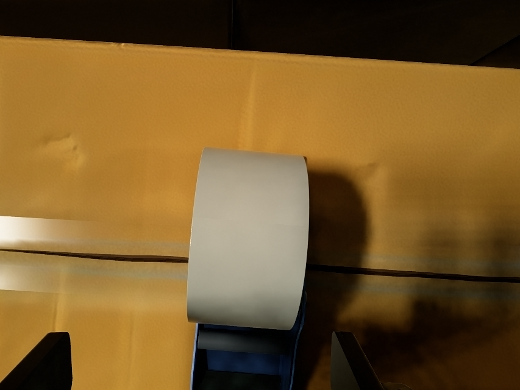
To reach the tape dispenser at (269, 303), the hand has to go right.
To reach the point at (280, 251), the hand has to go right.
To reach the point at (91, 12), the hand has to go left.
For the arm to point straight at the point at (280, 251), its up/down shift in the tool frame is 2.7 cm up.
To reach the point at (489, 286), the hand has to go right.
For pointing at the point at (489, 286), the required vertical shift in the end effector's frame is down.
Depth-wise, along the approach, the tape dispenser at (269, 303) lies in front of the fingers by 2.7 cm.
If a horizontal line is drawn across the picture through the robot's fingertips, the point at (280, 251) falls above it.
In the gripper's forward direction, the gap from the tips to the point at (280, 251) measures 2.3 cm.
